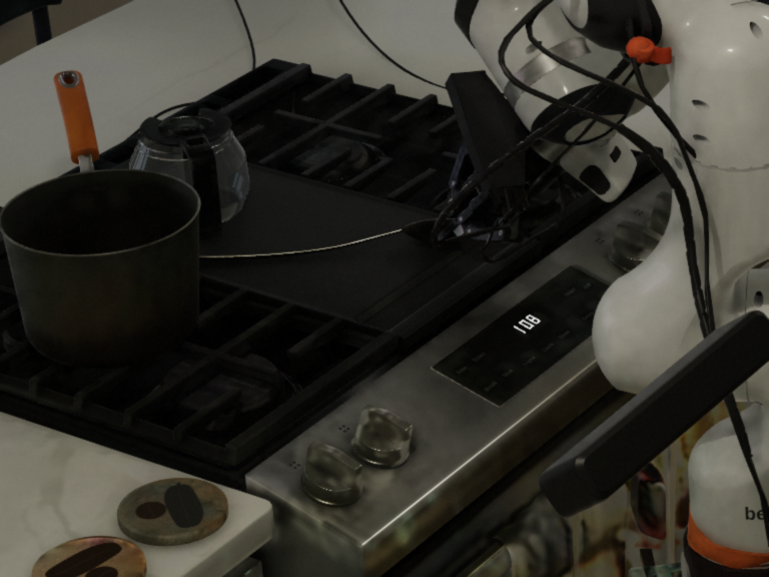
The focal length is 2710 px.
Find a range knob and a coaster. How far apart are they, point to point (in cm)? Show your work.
Range knob: at (330, 477), depth: about 239.5 cm
Coaster: at (163, 515), depth: about 236.0 cm
Gap across the image: about 14.8 cm
Depth gap = 239.5 - 236.0 = 3.5 cm
Total distance = sqrt(gap across the image^2 + depth gap^2) = sqrt(14.8^2 + 3.5^2) = 15.2 cm
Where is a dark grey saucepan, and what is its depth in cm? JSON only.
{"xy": [118, 252], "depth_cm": 248.3}
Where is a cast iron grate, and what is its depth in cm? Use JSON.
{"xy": [213, 359], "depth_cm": 256.3}
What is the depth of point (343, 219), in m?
2.82
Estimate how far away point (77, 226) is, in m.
2.66
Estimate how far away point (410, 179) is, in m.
3.02
